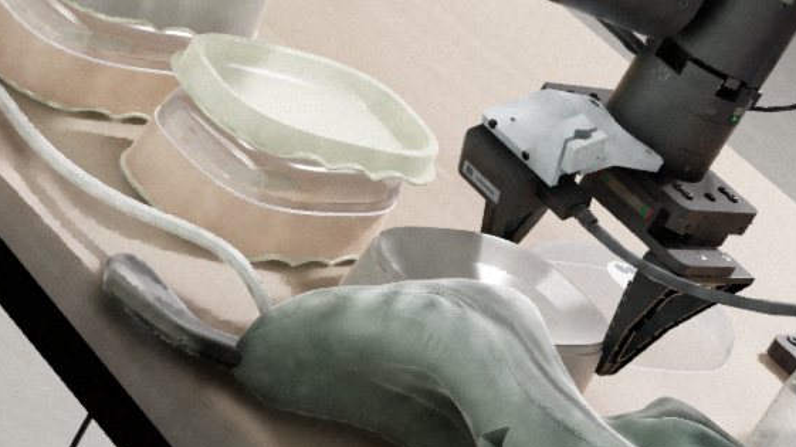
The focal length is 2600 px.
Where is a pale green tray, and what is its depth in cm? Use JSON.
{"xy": [271, 85], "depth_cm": 128.2}
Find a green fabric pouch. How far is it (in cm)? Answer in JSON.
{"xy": [451, 346], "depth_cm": 105.7}
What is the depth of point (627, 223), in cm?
119.7
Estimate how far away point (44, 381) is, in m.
2.63
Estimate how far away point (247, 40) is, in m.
1.28
